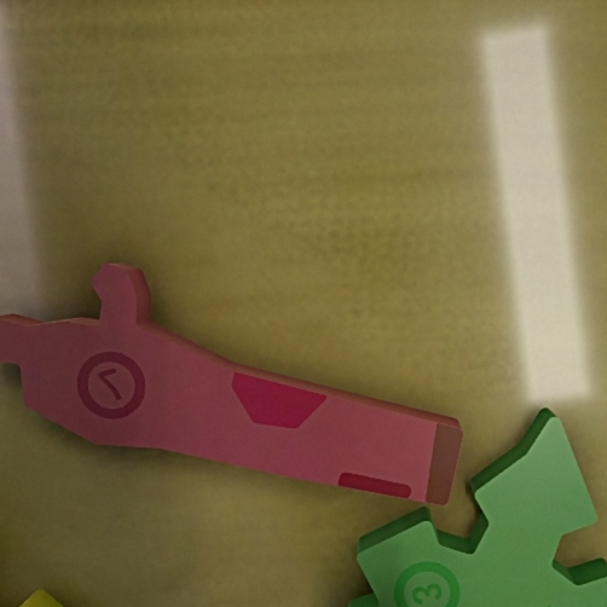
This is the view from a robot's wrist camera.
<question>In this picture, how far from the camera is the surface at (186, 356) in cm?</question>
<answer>11.9 cm</answer>
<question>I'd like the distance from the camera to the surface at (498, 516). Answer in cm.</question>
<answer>11.4 cm</answer>
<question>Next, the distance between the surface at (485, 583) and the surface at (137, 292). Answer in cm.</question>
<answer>7.5 cm</answer>
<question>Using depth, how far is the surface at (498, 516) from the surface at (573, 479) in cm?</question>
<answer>1.4 cm</answer>
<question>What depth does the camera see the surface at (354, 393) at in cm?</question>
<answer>12.3 cm</answer>
